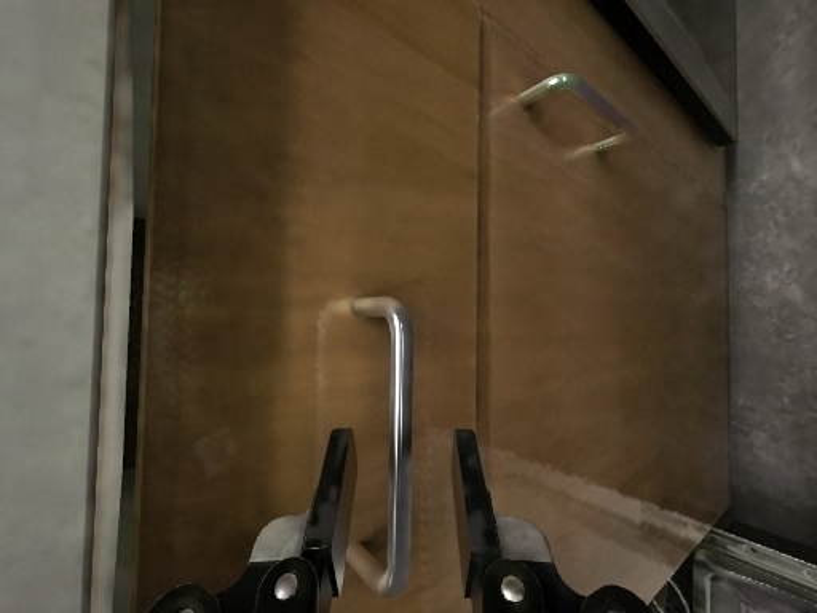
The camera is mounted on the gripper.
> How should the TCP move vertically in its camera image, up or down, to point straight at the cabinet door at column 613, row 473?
down
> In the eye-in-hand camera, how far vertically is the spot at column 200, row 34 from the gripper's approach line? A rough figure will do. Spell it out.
up: twelve centimetres
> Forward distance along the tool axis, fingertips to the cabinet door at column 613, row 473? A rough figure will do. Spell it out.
twelve centimetres
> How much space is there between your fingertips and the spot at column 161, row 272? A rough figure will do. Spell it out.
nine centimetres
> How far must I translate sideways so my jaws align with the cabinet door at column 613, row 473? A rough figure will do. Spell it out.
right: eighteen centimetres
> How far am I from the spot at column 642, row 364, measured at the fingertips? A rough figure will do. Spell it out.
thirty-two centimetres
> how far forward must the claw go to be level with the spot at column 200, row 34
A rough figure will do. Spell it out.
seven centimetres
